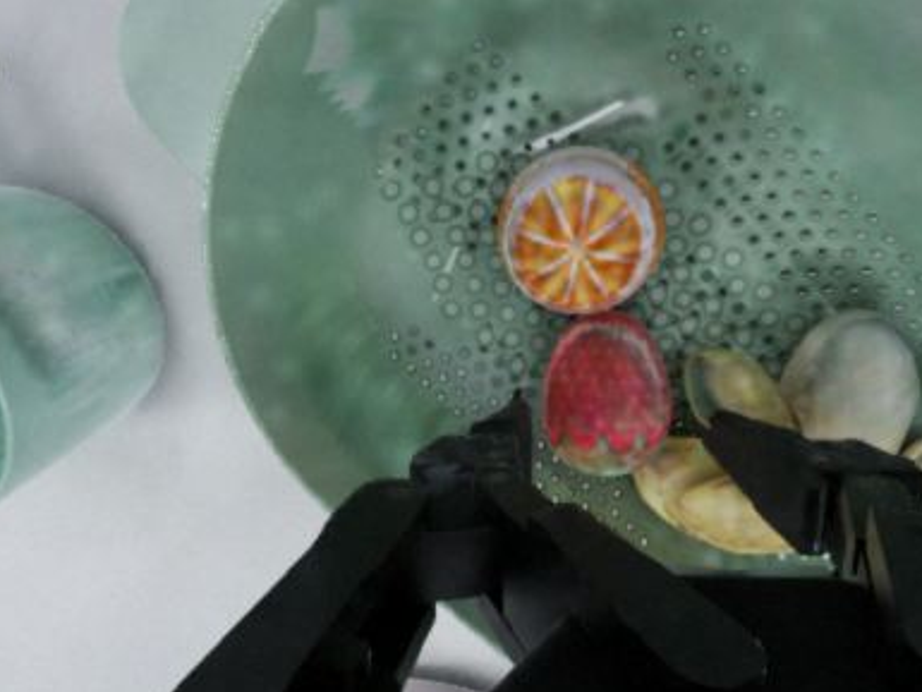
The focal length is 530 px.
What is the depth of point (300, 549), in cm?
28.5
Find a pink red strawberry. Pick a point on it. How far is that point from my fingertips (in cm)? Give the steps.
Where the fingertips would meet: at (612, 412), depth ~ 19.2 cm
Pink red strawberry: at (619, 432), depth ~ 17.9 cm
Ahead = object depth - fingertip depth = 17.9 - 19.2 = -1.3 cm
Right of the fingertips ~ 0.0 cm
Down from the fingertips ~ 0.5 cm
Distance = sqrt(ahead**2 + right**2 + down**2) = sqrt((-1.3)**2 + 0.0**2 + 0.5**2) = 1.4 cm
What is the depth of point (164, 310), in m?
0.245
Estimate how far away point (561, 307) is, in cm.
18.1
